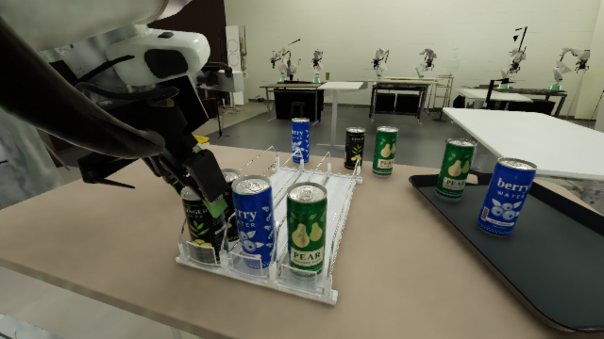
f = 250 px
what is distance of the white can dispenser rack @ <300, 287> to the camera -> It's 12.7 inches away.
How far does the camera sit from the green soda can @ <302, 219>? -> Looks like 11.8 inches.
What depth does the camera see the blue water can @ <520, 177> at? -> Looks like 15.4 inches.
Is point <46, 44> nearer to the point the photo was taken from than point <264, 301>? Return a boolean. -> True
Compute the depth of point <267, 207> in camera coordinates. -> The camera is 12.8 inches from point <267, 207>.
